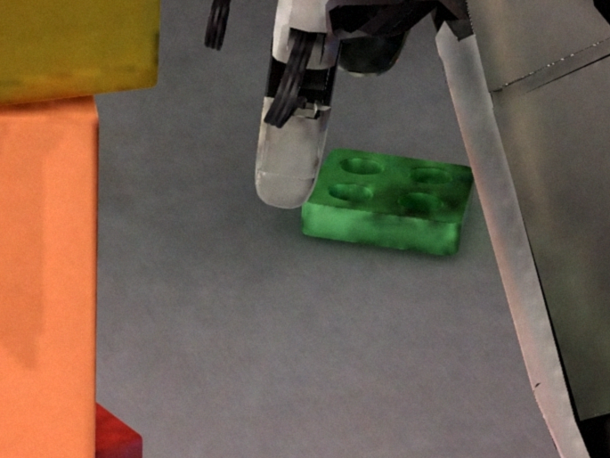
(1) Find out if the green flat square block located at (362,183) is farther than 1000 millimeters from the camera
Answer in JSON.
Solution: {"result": false}
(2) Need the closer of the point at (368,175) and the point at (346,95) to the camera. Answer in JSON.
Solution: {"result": "point at (368,175)"}
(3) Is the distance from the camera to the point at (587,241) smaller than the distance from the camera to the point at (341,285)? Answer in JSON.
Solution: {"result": true}
